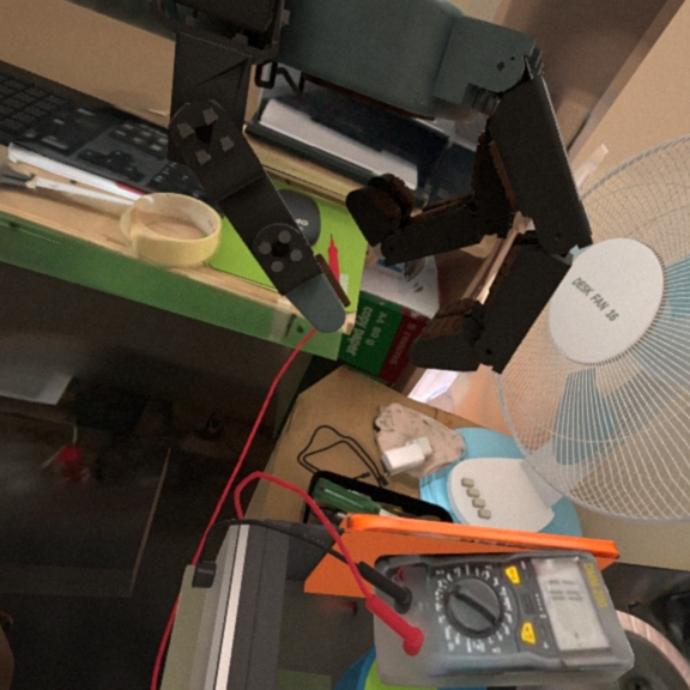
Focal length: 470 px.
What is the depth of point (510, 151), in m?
0.143
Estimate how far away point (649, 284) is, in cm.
43.4
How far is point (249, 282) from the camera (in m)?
0.460
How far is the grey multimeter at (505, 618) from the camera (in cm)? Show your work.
Actual size ≈ 13.8 cm
Edges: (373, 622), (618, 616)
Size in the image = √((618 - 373)² + (622 - 616)²) = 245 px
Depth = focal length · actual size / size in the image = 470 · 13.8 / 245 = 26.5 cm
